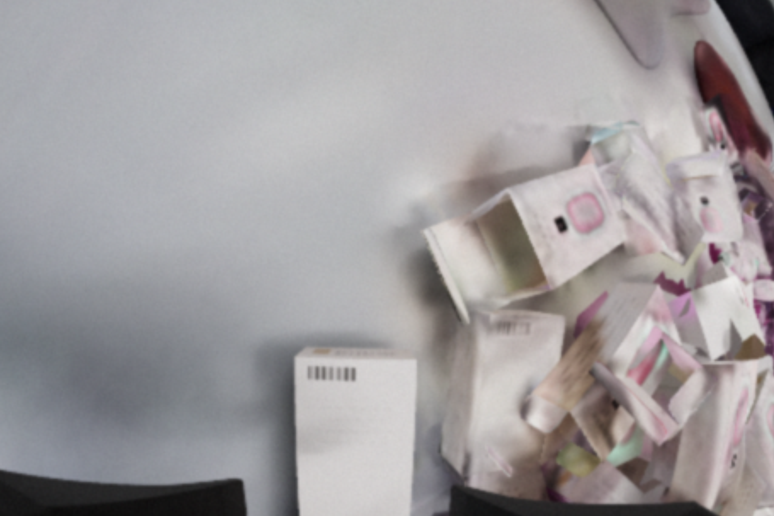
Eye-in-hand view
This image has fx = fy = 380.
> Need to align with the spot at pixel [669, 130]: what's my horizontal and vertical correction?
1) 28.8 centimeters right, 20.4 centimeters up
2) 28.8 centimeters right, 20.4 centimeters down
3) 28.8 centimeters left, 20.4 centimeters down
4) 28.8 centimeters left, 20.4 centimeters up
1)
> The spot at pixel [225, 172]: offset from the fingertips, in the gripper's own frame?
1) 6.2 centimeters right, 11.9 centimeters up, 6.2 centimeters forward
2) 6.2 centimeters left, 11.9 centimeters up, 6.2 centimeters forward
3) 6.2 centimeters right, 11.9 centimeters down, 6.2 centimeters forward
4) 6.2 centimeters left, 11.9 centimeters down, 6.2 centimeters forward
2)
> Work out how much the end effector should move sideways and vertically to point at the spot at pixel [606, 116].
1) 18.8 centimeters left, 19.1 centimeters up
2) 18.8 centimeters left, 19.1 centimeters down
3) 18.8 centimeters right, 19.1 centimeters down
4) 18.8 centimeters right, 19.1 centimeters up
4)
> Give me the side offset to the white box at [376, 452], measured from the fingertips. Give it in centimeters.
0.9 centimeters right
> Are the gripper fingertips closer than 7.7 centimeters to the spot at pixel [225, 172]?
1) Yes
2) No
2)
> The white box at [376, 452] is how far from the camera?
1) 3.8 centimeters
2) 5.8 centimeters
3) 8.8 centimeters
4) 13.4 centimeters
4)
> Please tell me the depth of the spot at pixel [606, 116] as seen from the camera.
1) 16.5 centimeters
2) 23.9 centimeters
2)
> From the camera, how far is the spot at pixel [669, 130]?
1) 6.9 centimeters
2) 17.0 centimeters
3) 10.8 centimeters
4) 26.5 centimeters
4)
